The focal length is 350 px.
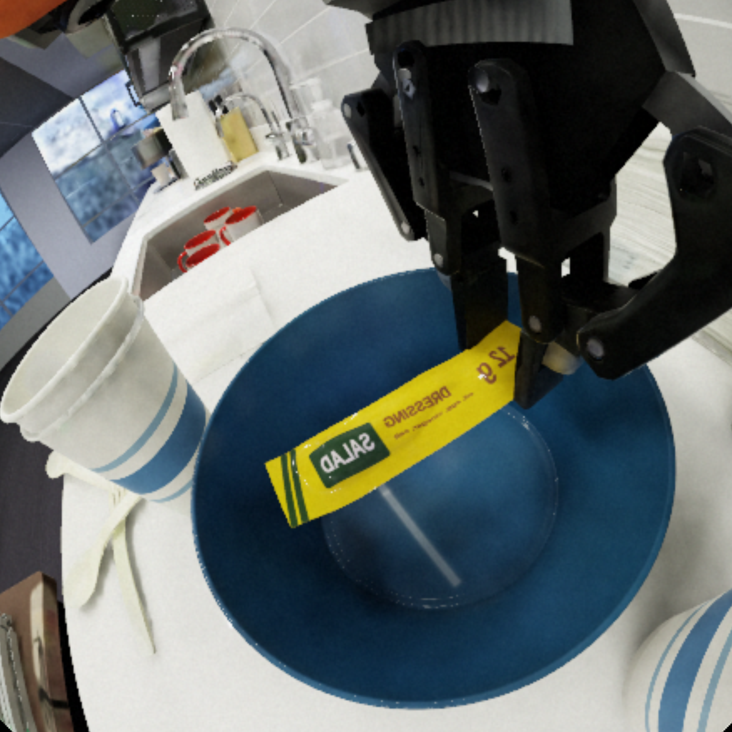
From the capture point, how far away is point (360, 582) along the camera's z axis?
0.451 feet

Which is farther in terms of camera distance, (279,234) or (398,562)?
(279,234)

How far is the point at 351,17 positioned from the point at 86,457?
64.2 centimetres

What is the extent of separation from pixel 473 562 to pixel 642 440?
8.4 centimetres

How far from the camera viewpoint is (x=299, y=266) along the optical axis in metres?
0.355

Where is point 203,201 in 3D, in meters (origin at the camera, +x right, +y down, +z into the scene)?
(-0.473, -0.475, 0.877)

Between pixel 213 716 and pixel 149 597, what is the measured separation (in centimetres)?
8.3

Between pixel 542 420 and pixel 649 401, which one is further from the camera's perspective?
pixel 542 420

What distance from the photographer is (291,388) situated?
0.173 meters

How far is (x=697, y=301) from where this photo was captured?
1.43 inches

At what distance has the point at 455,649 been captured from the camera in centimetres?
8.3

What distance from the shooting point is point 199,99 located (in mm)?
822

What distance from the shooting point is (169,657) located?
0.127 metres

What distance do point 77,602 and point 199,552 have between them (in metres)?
0.184

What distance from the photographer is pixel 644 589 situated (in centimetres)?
9.7

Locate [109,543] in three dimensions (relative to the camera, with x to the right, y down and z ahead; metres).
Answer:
(-0.185, 0.130, 0.187)

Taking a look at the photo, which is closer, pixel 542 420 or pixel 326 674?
pixel 326 674
